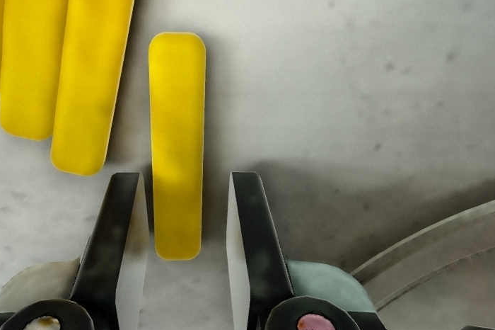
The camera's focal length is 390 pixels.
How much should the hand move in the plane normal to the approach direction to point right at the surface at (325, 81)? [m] right by 0.032 m, up by 0.027 m
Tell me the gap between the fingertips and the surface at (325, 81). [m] around 0.043 m
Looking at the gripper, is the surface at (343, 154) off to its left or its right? right
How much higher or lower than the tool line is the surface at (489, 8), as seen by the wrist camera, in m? up by 0.042 m
